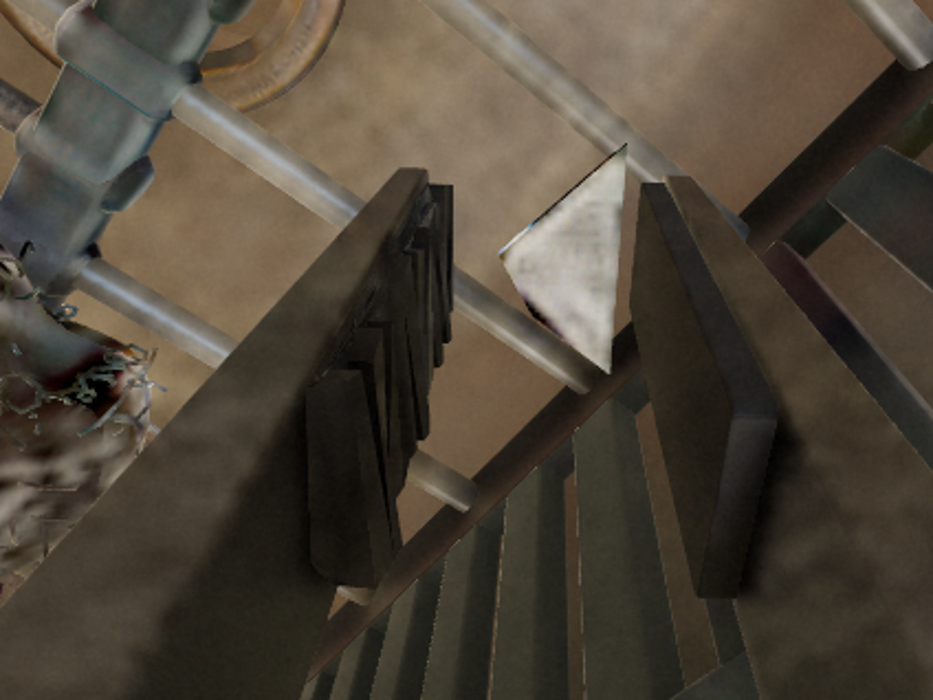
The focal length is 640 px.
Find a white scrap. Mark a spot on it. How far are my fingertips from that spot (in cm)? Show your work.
Where the fingertips would meet: at (543, 243), depth ≈ 8.8 cm
White scrap: at (568, 293), depth ≈ 10.2 cm
Forward = object depth - fingertip depth = 10.2 - 8.8 = 1.4 cm
Right of the fingertips ≈ 0.4 cm
Down from the fingertips ≈ 0.7 cm
Distance = √(forward² + right² + down²) = √(1.4² + 0.4² + 0.7²) = 1.6 cm
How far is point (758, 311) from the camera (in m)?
0.051
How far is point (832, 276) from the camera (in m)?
0.115
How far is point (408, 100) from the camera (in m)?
0.199
